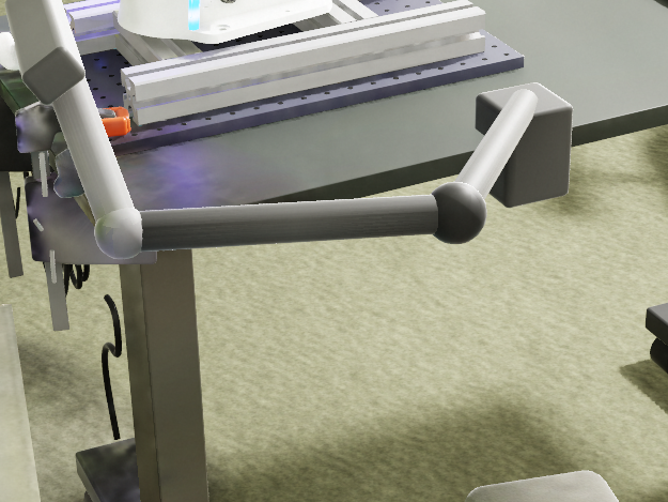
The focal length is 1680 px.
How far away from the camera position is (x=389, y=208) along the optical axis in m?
1.25

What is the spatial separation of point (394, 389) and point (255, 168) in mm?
1078

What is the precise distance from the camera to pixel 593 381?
2.60 metres

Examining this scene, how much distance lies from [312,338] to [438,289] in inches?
10.41

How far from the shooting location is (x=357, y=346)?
2.71m

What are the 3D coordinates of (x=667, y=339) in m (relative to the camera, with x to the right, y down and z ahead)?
(0.503, 0.134, 2.560)

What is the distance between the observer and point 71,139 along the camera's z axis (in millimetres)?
1220

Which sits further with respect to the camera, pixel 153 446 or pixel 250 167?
pixel 153 446

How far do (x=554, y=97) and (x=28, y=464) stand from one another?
0.63 metres

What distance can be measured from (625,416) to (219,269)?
2.616ft

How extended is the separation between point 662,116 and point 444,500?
2.763ft

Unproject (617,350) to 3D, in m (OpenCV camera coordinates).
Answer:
(0.448, 0.158, 2.679)

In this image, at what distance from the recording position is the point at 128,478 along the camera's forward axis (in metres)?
2.22

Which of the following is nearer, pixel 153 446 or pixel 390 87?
pixel 390 87

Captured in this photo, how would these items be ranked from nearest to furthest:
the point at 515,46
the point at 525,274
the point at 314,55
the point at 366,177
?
the point at 366,177, the point at 314,55, the point at 515,46, the point at 525,274

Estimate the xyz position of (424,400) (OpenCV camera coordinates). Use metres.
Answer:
(0.138, 0.228, 2.559)

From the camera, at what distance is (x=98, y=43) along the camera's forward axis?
70.60 inches

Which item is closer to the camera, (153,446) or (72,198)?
(72,198)

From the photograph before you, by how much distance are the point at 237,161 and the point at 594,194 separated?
5.573 ft

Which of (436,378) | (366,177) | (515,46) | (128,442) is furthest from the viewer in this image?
(436,378)

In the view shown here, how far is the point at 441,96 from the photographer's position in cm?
169.5

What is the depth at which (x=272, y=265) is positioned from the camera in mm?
2952

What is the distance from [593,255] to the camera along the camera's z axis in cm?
296.3
